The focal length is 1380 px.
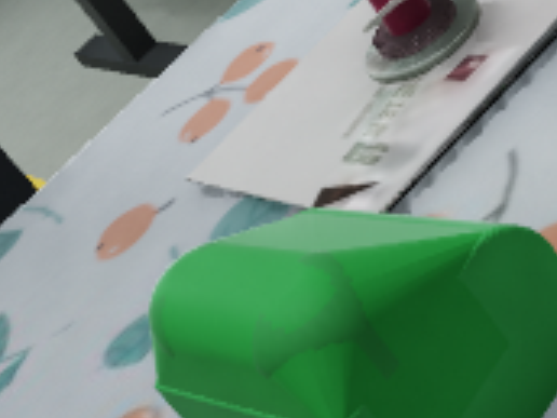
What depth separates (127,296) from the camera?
0.428 m

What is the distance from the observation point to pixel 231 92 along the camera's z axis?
499 mm

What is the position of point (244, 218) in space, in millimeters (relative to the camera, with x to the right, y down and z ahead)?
(-10, 3, 422)

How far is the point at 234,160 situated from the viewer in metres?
0.443

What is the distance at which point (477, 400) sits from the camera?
0.270 meters

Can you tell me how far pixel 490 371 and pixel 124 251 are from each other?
20.5cm

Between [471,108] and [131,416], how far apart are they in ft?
0.413

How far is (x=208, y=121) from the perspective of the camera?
1.613 feet

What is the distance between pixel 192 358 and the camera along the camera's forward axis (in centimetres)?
27.5

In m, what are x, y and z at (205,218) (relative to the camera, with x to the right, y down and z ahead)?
(-0.023, 0.003, 0.437)

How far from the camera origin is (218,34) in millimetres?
549

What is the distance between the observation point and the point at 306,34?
49.9 cm
